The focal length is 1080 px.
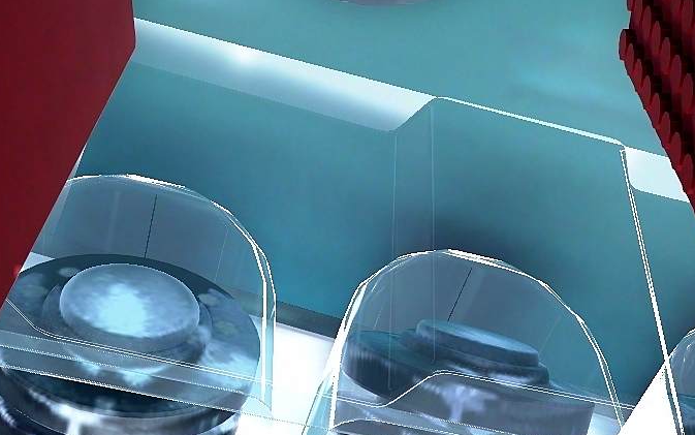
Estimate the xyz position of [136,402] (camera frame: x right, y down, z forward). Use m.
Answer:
(-0.026, 0.023, 0.132)

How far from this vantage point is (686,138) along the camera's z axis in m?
0.086

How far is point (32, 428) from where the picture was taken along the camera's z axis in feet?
0.453

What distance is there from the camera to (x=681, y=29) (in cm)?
9.0

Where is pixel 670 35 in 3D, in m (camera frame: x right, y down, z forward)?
(0.028, -0.016, 0.093)

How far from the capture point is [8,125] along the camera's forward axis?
7.3 centimetres

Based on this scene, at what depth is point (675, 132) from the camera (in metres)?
0.087

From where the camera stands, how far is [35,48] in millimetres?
78

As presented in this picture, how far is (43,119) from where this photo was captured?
0.263 feet

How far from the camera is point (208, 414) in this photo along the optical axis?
137 mm

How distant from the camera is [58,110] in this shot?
0.275 ft

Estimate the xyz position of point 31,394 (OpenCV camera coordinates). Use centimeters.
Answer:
(-3.8, 2.1, 13.1)
